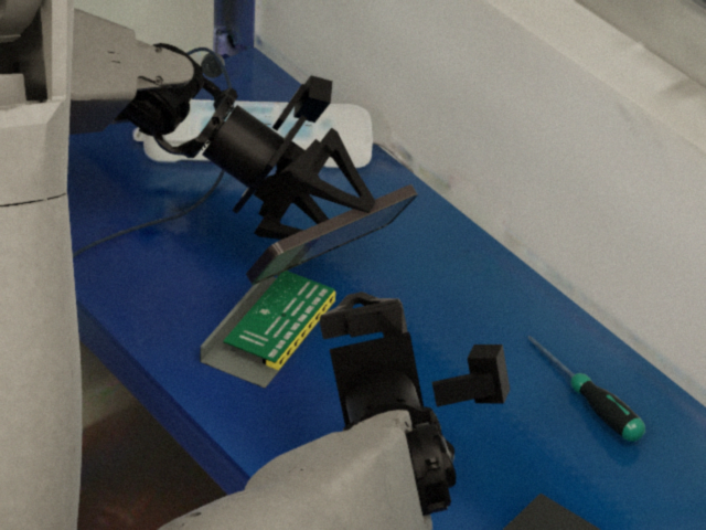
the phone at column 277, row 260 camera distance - 1.76 m.
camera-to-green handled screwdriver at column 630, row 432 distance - 1.75 m.
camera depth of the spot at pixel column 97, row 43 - 1.73 m.
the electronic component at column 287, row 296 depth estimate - 1.87 m.
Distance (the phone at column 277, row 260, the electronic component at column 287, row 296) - 0.12 m.
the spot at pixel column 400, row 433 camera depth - 1.39 m.
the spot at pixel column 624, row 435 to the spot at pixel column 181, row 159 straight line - 0.57 m.
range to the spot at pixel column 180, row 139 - 2.01 m.
